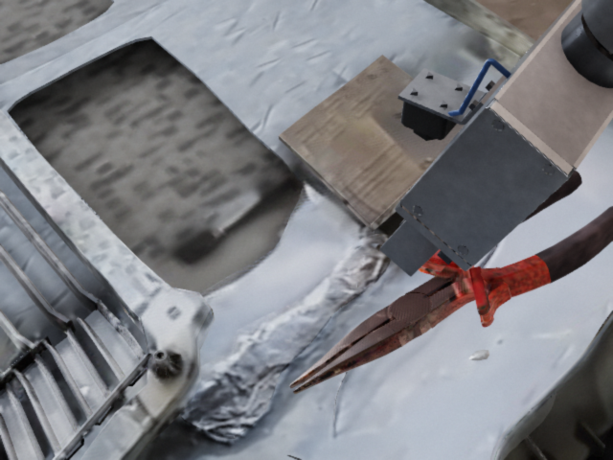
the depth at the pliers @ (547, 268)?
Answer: 24.6 inches.
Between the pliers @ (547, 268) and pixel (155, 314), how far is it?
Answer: 9.8 inches.
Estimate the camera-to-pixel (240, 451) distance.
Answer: 30.2 inches.
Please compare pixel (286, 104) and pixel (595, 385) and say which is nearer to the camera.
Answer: Pixel (595, 385).
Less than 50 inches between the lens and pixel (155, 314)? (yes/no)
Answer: Yes.
